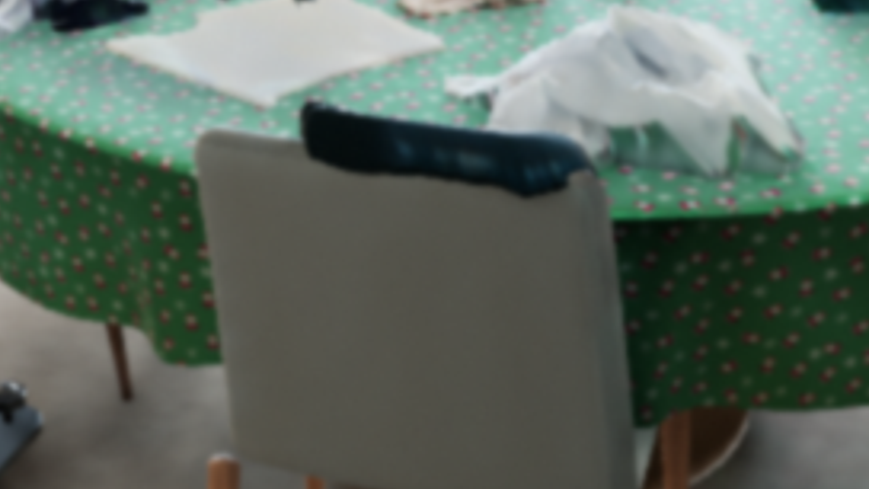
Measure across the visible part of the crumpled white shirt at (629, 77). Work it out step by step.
Real size: about 16.6 cm
Edge pixels: (620, 165), (638, 6)
Size in the image = sqrt((638 - 620)^2 + (165 - 6)^2) = 160 px
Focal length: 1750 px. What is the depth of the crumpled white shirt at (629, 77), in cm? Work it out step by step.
Depth = focal length * real size / size in the image = 1750 * 16.6 / 160 = 181.6 cm
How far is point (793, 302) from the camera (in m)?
1.72
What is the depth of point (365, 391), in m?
1.76
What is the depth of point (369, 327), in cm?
169.7
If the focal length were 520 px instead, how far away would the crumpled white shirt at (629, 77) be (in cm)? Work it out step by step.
Depth = focal length * real size / size in the image = 520 * 16.6 / 160 = 54.0 cm
